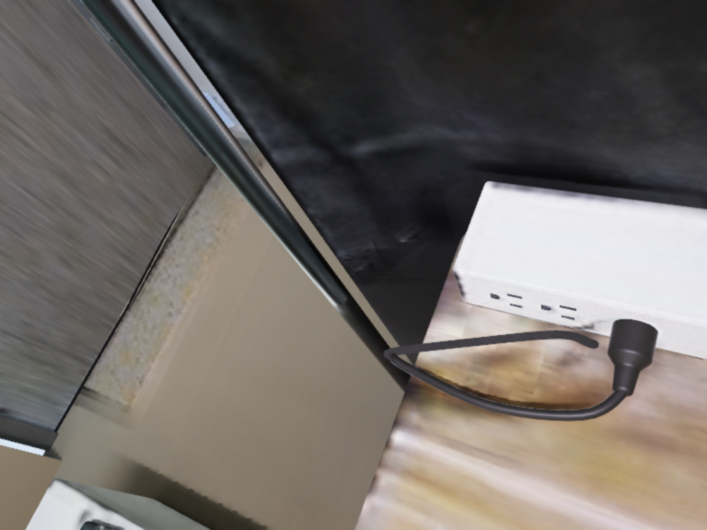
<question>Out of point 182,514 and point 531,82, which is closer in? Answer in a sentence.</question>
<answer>I'd say point 531,82.</answer>
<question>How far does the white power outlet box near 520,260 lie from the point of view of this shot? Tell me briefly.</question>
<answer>About 0.324 m.</answer>
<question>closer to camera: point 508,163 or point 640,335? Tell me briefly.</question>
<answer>Going with point 640,335.</answer>
